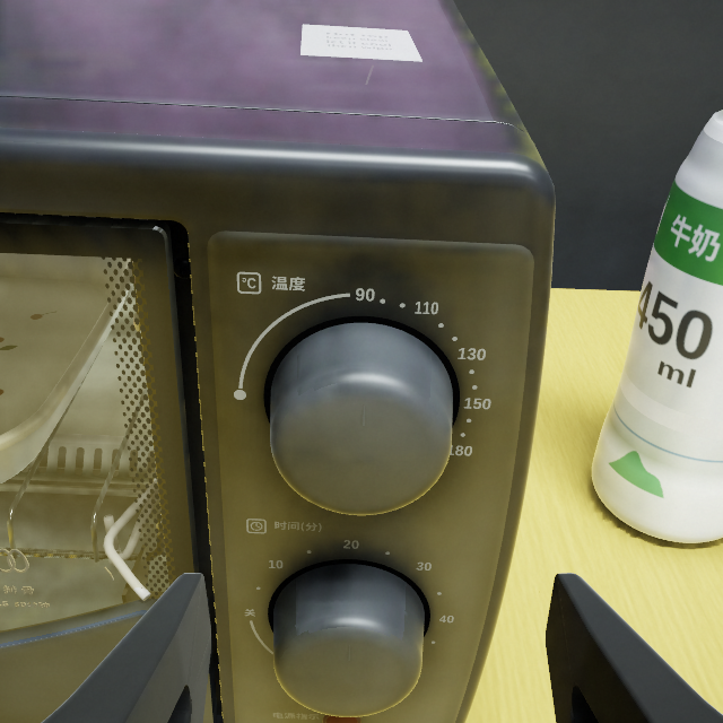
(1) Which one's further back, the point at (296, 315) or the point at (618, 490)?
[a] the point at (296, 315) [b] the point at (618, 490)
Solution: [b]
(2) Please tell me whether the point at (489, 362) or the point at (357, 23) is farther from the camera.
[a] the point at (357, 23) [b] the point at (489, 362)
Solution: [a]
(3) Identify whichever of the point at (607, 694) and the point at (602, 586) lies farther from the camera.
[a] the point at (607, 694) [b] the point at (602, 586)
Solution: [b]
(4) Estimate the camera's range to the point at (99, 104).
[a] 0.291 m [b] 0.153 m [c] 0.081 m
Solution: [b]
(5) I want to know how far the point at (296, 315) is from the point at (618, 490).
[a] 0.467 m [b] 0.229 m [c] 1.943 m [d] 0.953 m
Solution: [b]
